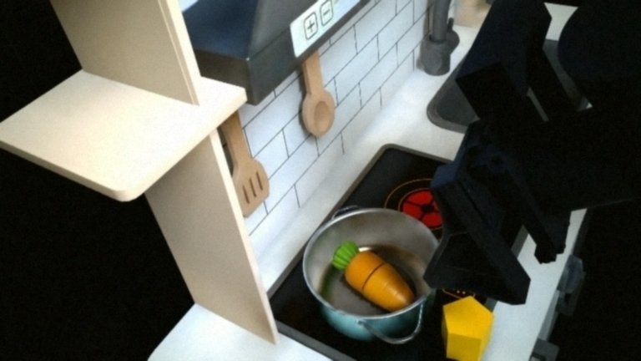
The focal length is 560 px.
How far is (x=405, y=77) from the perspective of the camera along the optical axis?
0.77 meters

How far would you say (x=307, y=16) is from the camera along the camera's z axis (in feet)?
1.14

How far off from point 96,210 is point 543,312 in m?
1.07

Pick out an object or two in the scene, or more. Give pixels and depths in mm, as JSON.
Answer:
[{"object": "yellow pentagonal block", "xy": [470, 338], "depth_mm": 435}, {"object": "carrot", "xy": [382, 292], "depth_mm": 485}, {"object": "wooden spoon", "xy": [321, 103], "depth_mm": 551}, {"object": "tap spout", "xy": [438, 24], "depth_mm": 729}]

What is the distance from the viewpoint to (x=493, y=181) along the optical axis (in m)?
0.34

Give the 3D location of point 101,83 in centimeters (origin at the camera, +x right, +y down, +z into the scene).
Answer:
(-13.8, -6.1, 34.9)

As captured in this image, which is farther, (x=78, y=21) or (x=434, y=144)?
(x=434, y=144)

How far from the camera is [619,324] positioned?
3.500ft

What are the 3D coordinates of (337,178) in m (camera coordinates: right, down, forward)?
(0.020, -0.002, 0.648)

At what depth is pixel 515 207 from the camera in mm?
327

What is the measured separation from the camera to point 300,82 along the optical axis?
1.802ft

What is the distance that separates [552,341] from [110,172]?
1000mm

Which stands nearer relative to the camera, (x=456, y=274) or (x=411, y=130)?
(x=456, y=274)

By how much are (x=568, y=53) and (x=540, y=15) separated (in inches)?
2.84

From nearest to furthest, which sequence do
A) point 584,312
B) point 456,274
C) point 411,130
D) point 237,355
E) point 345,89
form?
point 456,274 < point 237,355 < point 345,89 < point 411,130 < point 584,312

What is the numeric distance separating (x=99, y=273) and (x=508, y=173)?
3.972ft

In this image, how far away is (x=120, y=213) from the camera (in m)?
1.44

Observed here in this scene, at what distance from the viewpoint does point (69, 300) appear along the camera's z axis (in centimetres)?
127.3
